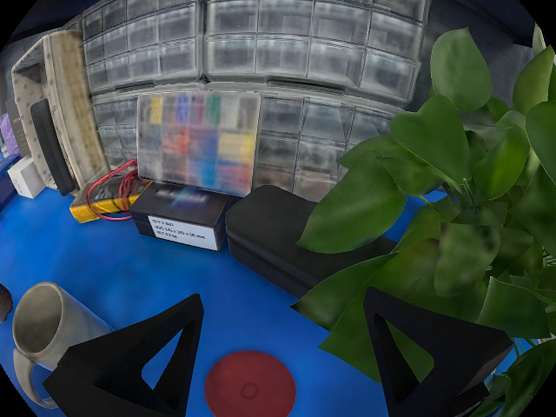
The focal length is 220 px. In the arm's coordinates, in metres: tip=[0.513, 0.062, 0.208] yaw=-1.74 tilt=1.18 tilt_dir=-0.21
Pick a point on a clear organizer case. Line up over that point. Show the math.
Clear organizer case: pixel (218, 159)
Going straight down, the gripper lands at: (271, 352)
Gap right in the picture: about -0.074 m
Gap up in the picture: about 0.196 m
Picture right, in the arm's axes = (cos(yaw), sin(yaw)) = (cos(-1.74), sin(-1.74)) = (-0.168, -0.986)
Picture up, in the arm's axes = (-sin(yaw), cos(yaw)) = (0.986, -0.168)
Move = gap right * picture right + gap up * picture up = -0.074 * (-0.168, -0.986) + 0.196 * (0.986, -0.168) = (0.206, 0.040) m
Target = tip + move = (0.513, 0.062) + (0.206, 0.040) = (0.719, 0.102) m
Distance to move = sqrt(0.206^2 + 0.040^2) = 0.210 m
Lined up already (within 0.02 m)? 0.210 >= 0.02, so no
